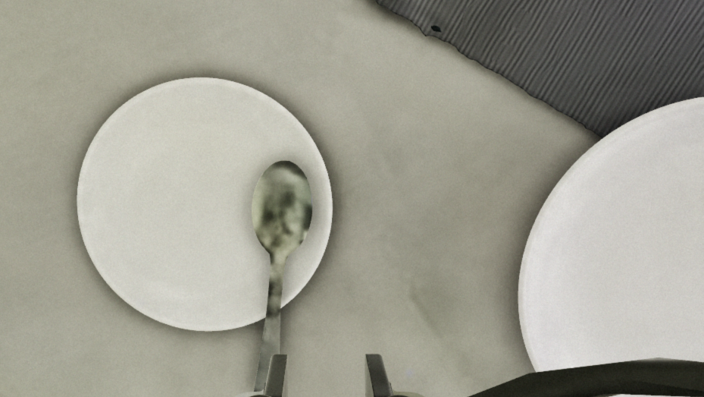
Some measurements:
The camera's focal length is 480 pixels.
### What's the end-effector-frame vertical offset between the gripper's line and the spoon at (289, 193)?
up: 7 cm

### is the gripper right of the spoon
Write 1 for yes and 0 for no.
1

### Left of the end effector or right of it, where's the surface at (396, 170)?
right

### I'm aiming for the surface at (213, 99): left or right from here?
left

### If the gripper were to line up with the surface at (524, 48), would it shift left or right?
right

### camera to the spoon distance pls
26 cm

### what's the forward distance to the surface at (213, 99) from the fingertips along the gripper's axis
7 cm

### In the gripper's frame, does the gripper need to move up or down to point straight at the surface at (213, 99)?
up

